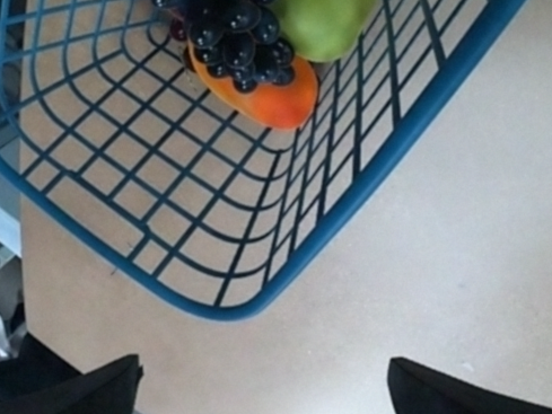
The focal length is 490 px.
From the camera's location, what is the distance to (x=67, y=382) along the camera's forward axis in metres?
0.115

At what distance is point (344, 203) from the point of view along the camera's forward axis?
0.669 feet

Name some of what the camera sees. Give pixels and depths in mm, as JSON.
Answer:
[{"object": "black grapes", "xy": [206, 2], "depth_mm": 246}, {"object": "blue plastic basket", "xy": [476, 43], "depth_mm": 144}]

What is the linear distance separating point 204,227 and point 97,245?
73 millimetres

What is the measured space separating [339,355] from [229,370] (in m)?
0.191

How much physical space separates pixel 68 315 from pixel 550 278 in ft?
2.422

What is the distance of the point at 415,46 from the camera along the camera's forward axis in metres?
0.322

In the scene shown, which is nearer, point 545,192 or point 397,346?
point 545,192

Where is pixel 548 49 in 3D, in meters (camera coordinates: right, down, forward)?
(0.183, -0.102, 0.284)

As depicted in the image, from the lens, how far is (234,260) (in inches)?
12.36

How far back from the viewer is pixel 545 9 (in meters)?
0.270

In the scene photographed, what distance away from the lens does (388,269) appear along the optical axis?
1.474 feet

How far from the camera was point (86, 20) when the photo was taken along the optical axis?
1.365 feet

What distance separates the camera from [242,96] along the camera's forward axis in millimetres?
329

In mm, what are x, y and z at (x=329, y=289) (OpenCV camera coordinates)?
(54, 84, 496)

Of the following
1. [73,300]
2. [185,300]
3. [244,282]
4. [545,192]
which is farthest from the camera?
[73,300]

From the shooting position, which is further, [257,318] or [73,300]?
[73,300]

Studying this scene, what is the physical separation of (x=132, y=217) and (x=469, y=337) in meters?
0.346
